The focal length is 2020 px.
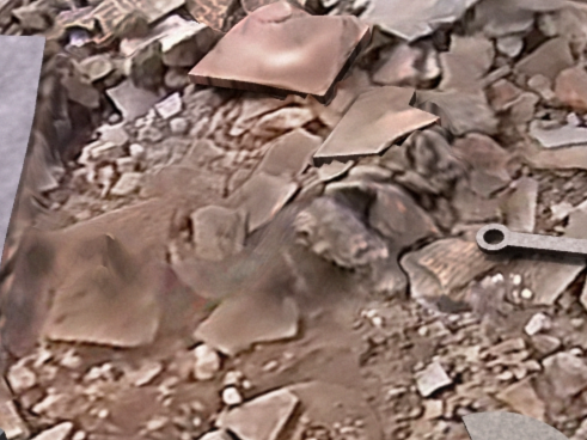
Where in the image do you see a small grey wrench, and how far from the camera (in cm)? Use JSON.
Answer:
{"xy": [572, 250], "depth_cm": 103.5}

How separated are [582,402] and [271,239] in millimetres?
180

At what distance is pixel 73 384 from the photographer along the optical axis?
39.97 inches

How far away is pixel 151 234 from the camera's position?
1.070 meters

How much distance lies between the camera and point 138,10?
1176 millimetres

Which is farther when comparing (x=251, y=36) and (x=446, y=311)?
(x=251, y=36)

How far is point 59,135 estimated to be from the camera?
113.0cm

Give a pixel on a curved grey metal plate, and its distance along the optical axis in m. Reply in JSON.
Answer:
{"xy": [488, 427], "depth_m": 0.984}

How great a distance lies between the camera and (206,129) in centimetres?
111.9

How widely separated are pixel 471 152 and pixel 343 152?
0.070 metres

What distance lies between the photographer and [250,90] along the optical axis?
1.129 metres

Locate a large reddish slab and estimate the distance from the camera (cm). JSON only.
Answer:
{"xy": [281, 57], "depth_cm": 113.2}

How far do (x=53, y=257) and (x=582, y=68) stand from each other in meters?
0.313

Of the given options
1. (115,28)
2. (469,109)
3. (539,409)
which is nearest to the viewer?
(539,409)

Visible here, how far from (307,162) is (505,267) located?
11.9 cm

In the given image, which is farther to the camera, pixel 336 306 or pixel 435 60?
pixel 435 60

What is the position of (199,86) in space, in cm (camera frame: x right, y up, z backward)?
(-5.3, 7.5, -114.1)

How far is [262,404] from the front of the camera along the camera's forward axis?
1007mm

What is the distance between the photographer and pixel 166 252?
106.5cm

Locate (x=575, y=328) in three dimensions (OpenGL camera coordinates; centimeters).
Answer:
(14.1, -5.4, -101.6)
